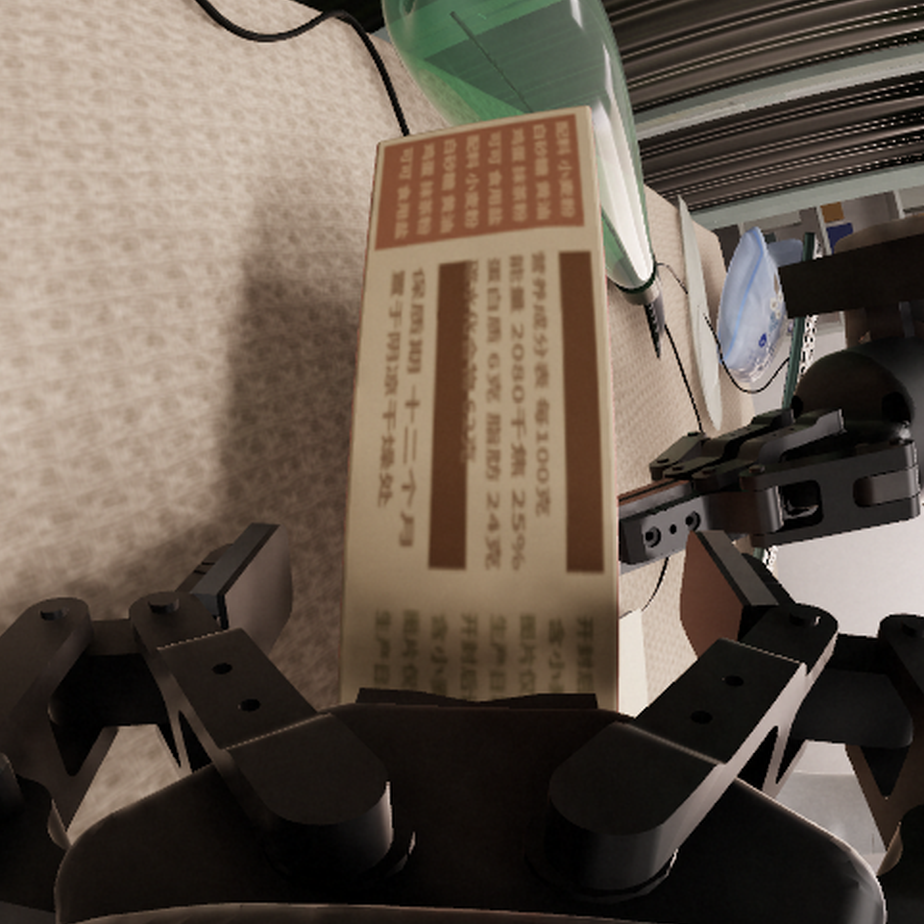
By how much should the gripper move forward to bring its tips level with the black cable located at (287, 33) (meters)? 0.088 m ahead.
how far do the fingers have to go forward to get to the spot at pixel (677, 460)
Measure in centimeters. Roughly 11.1 cm ahead of the tips.
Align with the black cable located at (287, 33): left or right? The answer is left.
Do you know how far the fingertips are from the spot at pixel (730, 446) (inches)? It's 5.2 in.
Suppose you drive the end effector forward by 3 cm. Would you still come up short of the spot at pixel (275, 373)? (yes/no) Yes.
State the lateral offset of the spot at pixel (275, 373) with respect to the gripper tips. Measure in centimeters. For the spot at pixel (275, 373): 5.9 cm left.
